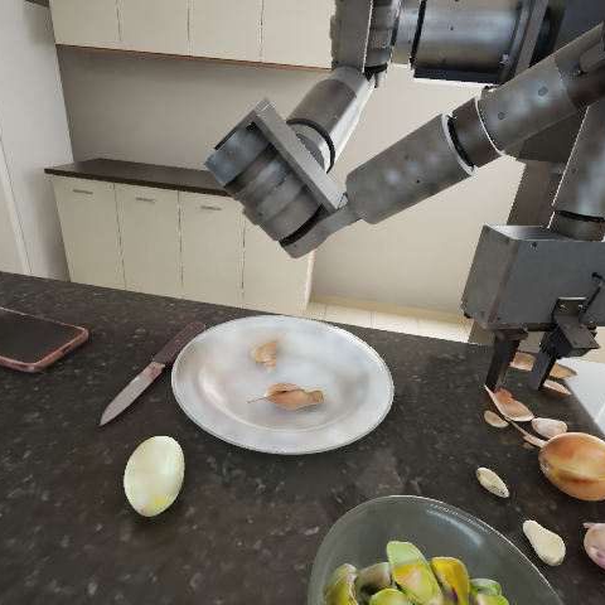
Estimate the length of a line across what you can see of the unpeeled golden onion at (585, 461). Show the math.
Real span ≈ 5.2 cm
Edges: (565, 492), (600, 439)
Apparent span = sqrt((600 - 565)^2 + (492 - 439)^2) = 64 px
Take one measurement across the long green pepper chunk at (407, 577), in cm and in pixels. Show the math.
Real span ≈ 2.5 cm
Edges: (394, 584), (429, 567)
Apparent span = sqrt((429 - 394)^2 + (584 - 567)^2) = 39 px
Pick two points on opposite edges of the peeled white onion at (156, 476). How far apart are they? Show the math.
Real span ≈ 4.0 cm
Edges: (124, 476), (182, 476)
Apparent span = 182 - 124 = 58 px
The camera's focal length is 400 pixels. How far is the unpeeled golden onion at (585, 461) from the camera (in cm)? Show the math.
Distance = focal length * real span / apparent span = 400 * 5.2 / 64 = 32.5 cm
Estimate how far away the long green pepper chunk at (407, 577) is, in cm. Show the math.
Distance = focal length * real span / apparent span = 400 * 2.5 / 39 = 25.6 cm
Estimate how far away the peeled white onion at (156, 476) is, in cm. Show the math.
Distance = focal length * real span / apparent span = 400 * 4.0 / 58 = 27.6 cm
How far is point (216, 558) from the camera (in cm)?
26.8
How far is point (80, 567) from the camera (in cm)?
25.5
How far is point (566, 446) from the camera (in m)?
0.327
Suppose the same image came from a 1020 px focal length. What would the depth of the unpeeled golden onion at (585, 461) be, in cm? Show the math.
Distance = focal length * real span / apparent span = 1020 * 5.2 / 64 = 82.9 cm
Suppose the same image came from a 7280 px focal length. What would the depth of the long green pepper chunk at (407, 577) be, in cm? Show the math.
Distance = focal length * real span / apparent span = 7280 * 2.5 / 39 = 466.7 cm
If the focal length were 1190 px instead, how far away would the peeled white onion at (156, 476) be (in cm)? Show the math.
Distance = focal length * real span / apparent span = 1190 * 4.0 / 58 = 82.1 cm
